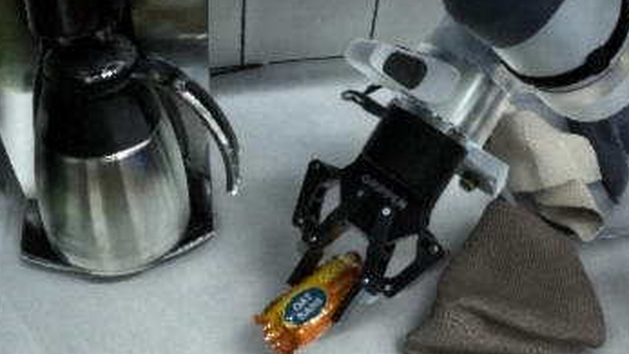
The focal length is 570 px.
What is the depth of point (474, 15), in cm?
30.5
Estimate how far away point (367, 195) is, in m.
0.446
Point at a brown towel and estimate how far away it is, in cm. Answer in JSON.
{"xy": [528, 298], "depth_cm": 52.8}
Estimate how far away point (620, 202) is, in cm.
68.3
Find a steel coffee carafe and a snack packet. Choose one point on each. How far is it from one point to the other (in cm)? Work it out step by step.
Steel coffee carafe: pixel (87, 135), depth ~ 42.5 cm
Snack packet: pixel (314, 304), depth ~ 45.4 cm
Offset across the image ~ 22.6 cm
Depth offset = 45.4 - 42.5 = 2.9 cm
Total distance = sqrt(offset across the image**2 + depth offset**2) = sqrt(22.6**2 + 2.9**2) = 22.8 cm
